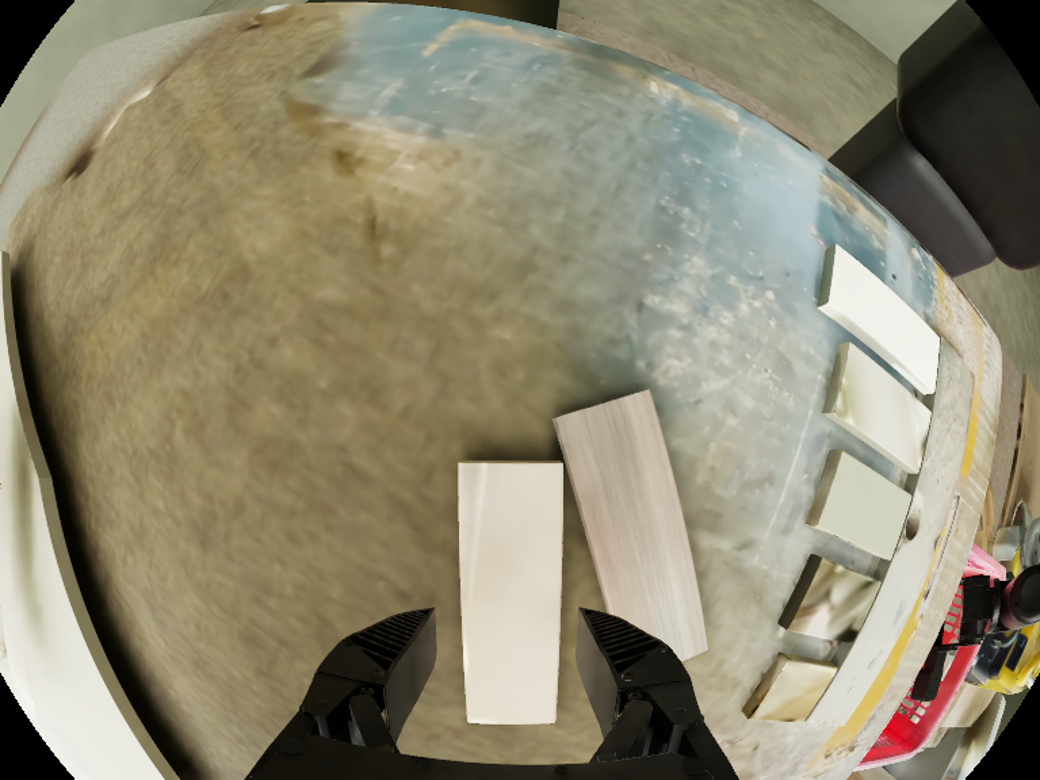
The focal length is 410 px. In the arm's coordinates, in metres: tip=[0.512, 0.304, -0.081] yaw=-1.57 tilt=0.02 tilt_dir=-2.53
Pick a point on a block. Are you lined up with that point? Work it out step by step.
Block: at (852, 386)
Going straight down, the gripper lands at: (507, 612)
Error right in the image ≈ 0.202 m
Error up in the image ≈ 0.108 m
Image right, in the arm's axes = (cos(yaw), sin(yaw)) = (cos(-1.57), sin(-1.57)) = (0.001, -1.000)
Image up, in the arm's axes = (-sin(yaw), cos(yaw)) = (1.000, 0.001)
Move = error right × image right + error up × image up = 0.202 × (0.001, -1.000) + 0.108 × (1.000, 0.001) = (0.108, -0.202) m
Goal = tip + move = (0.512, 0.304) + (0.108, -0.202) = (0.620, 0.102) m
Length of the move = √(0.108² + (-0.202)²) = 0.229 m
Lined up (within 0.02 m)? 0.229 ≥ 0.02, so no
